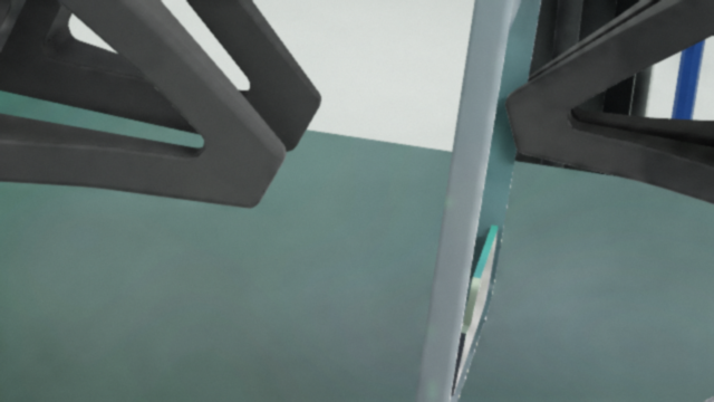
From the lens, the spot at pixel (338,270) is about 79 centimetres away.
Measured in 3D, the distance from the spot at pixel (542,233) to the spot at pixel (678,246) is 6 centimetres.
The depth of the spot at pixel (694,131) is 45 centimetres.
Of the spot at pixel (266,276) and the spot at pixel (290,122), nearest the camera position is the spot at pixel (290,122).
The spot at pixel (678,246) has a depth from the camera of 80 centimetres.
